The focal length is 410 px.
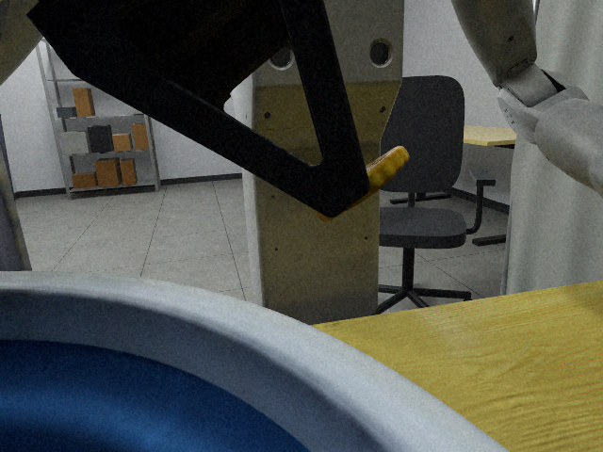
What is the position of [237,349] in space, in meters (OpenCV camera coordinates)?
(-0.012, 0.023, 0.075)

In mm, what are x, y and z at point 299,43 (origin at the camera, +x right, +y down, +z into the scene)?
(-1, -44, 100)

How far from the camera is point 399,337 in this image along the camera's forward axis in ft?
1.707

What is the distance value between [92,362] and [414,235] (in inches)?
65.54

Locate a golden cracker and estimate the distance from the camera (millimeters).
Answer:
(391, 165), 117 millimeters

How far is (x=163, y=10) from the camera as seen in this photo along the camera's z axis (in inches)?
3.93

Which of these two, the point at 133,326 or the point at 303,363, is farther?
the point at 133,326

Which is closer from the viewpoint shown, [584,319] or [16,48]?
[16,48]

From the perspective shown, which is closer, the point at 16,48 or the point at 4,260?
the point at 16,48

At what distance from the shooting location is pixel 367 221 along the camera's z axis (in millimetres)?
605

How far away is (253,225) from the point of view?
1.972ft

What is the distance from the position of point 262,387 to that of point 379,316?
0.521 meters

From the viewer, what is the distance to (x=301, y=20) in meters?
0.097

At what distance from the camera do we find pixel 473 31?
701 mm

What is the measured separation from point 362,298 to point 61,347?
1.851 feet

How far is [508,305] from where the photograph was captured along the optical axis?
1.922ft

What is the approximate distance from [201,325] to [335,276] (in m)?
0.543

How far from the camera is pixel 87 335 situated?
0.323 ft
